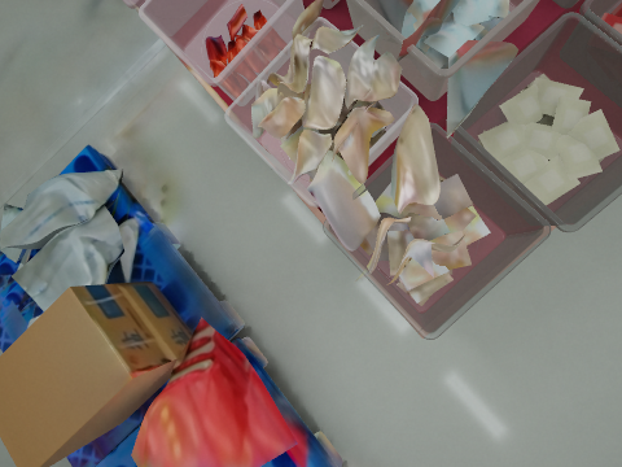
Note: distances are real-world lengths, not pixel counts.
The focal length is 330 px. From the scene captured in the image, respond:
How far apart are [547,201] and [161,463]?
1417 mm

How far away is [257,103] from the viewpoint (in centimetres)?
66.4

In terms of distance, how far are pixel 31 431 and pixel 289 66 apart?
1362 millimetres

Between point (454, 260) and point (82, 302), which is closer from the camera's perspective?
point (454, 260)

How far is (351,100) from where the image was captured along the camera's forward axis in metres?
0.63

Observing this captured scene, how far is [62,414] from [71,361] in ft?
0.54

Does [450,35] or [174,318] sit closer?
[450,35]

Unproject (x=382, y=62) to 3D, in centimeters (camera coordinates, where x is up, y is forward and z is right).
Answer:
(32.2, 60.8, 13.8)

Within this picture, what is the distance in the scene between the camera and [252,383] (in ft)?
3.93

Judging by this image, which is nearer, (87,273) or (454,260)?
(454,260)

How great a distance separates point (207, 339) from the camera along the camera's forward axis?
126.2 centimetres

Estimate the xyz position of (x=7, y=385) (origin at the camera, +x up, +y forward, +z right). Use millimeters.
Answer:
(-504, 1122, -1003)

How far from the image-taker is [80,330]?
108.0cm

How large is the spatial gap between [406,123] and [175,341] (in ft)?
3.87

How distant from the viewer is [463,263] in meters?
0.63

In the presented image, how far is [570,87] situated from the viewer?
2.085 ft

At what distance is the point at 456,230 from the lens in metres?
0.67
